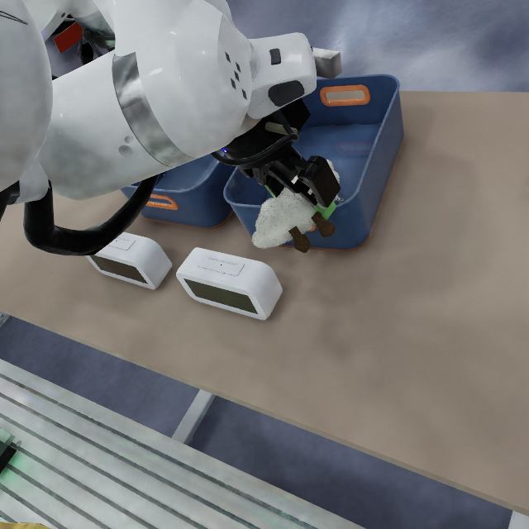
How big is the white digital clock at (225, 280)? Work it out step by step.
Real span ≈ 14.1 cm
Endpoints: (179, 267), (280, 296)
Apparent span = √((280 - 179)² + (296 - 267)²) = 105 px
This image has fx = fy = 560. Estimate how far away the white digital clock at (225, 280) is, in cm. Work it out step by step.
Depth = focal length × real span / apparent span = 560 × 14.1 / 105 = 75.2 cm
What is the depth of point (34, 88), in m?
0.21
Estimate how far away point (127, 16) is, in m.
0.39
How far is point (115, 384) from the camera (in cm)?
191.8
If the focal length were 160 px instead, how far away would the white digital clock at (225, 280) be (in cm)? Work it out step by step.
Depth = focal length × real span / apparent span = 160 × 14.1 / 105 = 21.5 cm
